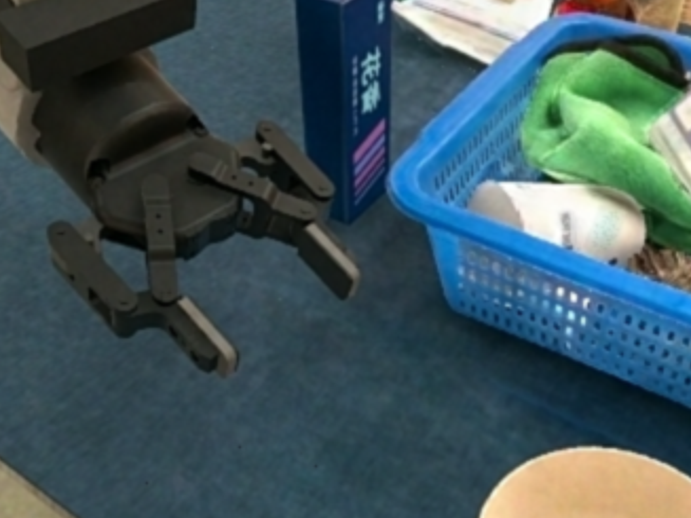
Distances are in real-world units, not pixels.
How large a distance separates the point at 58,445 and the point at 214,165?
17.9 centimetres

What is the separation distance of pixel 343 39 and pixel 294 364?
196mm

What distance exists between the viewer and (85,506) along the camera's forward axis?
44.9cm

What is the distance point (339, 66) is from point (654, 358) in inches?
10.03

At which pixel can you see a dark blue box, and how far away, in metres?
(345, 142), 0.580 metres

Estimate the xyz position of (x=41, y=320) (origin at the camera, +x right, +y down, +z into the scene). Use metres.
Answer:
(-0.192, 0.039, 0.557)

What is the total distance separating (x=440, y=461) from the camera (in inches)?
18.31

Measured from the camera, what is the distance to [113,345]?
0.538 m

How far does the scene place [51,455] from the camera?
0.474 meters

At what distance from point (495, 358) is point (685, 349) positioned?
11.8cm

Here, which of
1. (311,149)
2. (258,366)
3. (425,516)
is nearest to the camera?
(425,516)

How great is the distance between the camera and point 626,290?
416 mm

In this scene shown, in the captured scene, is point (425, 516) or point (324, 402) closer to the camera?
point (425, 516)

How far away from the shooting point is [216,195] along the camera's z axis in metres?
0.444

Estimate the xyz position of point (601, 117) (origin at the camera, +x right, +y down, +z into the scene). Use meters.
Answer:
(0.154, -0.084, 0.530)

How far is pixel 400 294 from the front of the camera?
569mm

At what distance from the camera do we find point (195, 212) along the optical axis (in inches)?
17.12

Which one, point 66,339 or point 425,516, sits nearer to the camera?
point 425,516
